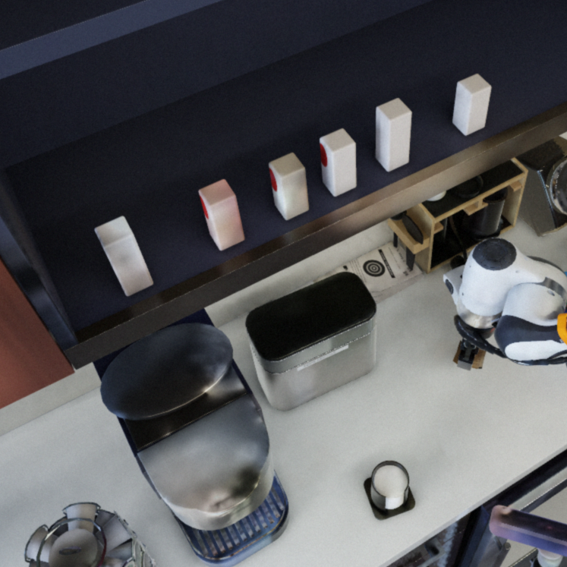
1. Please report the distance between the lens and the white box at pixel column 470, row 115. In meters, please. Roughly is fine. Return JSON.
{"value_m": 1.02}
2. What's the camera depth reading for the steel bin at pixel column 340, row 325 in meters? Roughly is fine. Return JSON.
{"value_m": 1.38}
3. What's the camera depth reading for the pod coffee machine at pixel column 169, row 435 in meters? Roughly is fine. Return JSON.
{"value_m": 1.18}
4. What is the distance between the camera and the spot at pixel column 281, row 127 in meters? Roughly is fine. Return JSON.
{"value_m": 1.09}
5. Range to the spot at pixel column 477, row 55 in meters? Roughly is fine. Return JSON.
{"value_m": 1.15}
6. From the pod coffee machine at pixel column 169, row 435, how far is the steel bin at pixel column 340, row 325 in meters? Roughly is fine. Return JSON.
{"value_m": 0.37}
7. The spot at pixel column 479, row 521 vs the spot at pixel column 62, row 293: is the first one nearer the camera? Return JSON.
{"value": false}
